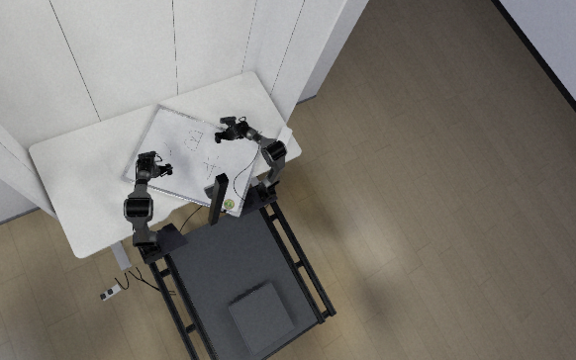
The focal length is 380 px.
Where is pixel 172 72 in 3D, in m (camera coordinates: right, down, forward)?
(-0.562, -0.528, 1.879)

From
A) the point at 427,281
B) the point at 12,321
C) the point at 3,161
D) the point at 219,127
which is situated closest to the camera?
the point at 3,161

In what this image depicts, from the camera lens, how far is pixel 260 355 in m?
1.803

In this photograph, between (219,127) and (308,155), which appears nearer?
(219,127)

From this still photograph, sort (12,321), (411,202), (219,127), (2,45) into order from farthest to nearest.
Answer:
(411,202) → (12,321) → (219,127) → (2,45)

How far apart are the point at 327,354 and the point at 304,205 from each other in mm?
1022

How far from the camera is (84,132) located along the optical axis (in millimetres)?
1920

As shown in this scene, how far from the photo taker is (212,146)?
2028mm

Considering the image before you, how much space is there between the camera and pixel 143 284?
8.112ft

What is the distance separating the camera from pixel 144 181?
152.8 cm

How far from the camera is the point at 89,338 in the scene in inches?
91.46

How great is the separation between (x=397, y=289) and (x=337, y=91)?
1699 millimetres

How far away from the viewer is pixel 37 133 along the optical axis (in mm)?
1787

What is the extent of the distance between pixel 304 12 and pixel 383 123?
1894mm

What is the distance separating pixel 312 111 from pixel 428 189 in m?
1.187

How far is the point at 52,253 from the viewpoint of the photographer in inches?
95.23

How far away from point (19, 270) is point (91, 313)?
19.00 inches

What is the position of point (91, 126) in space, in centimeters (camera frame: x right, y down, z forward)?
(-96.7, -27.0, 193.6)

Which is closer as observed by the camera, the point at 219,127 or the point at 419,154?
the point at 219,127

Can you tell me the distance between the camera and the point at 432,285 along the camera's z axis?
2905mm

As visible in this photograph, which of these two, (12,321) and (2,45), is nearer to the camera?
(2,45)

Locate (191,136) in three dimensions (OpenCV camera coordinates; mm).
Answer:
(-501, -228, 2019)

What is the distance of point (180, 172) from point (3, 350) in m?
1.414
